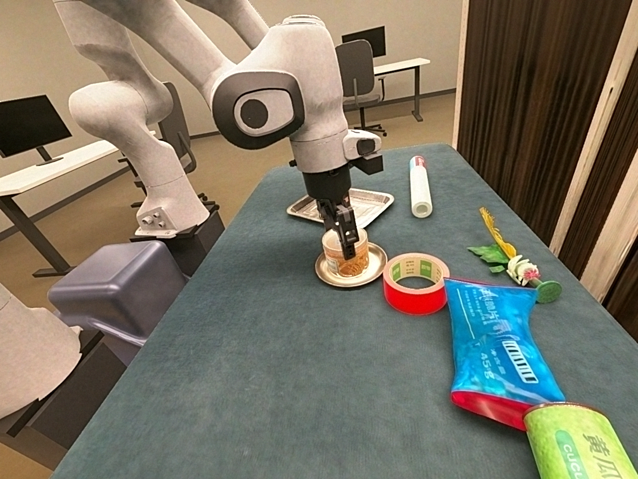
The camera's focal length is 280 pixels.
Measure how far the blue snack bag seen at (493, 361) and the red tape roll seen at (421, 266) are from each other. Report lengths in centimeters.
19.3 cm
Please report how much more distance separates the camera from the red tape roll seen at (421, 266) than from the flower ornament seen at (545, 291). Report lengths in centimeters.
8.8 cm
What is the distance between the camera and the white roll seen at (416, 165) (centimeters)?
80.5 cm
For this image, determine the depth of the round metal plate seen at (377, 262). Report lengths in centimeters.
55.3 cm
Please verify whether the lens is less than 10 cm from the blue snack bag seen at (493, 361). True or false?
false
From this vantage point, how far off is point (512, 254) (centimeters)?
46.9 cm
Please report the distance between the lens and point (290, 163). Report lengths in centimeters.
42.5 cm
